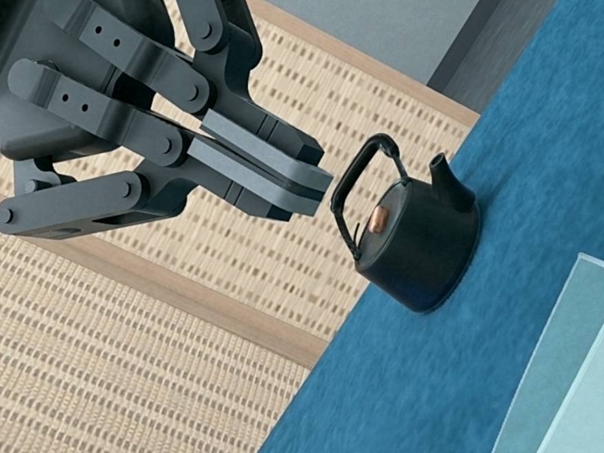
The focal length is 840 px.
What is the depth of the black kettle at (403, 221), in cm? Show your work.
True size ≈ 10.0 cm
Edge pixels: (364, 277), (447, 161)
Apparent size = sqrt((447 - 364)^2 + (277 - 161)^2) = 143 px
Distance = focal length * true size / apparent size = 840 * 10.0 / 143 = 58.7 cm
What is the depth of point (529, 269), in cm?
48.4
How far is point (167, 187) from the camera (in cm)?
25.4
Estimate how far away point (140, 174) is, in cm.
25.4
